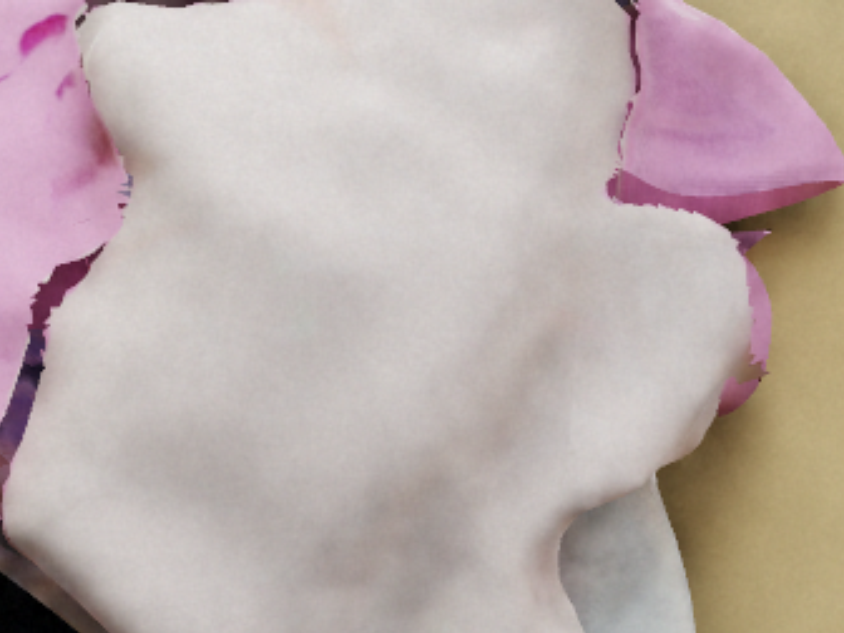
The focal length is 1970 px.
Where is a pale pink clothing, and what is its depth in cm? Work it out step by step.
Location: (433, 380)
Opposite edges: (35, 395), (717, 395)
Size in the image = 717 - 35 = 682 px
Actual size: about 18.3 cm
Distance = focal length * actual size / size in the image = 1970 * 18.3 / 682 = 52.9 cm
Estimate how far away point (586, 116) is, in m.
0.54
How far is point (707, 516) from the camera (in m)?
0.58
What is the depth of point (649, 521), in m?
0.56
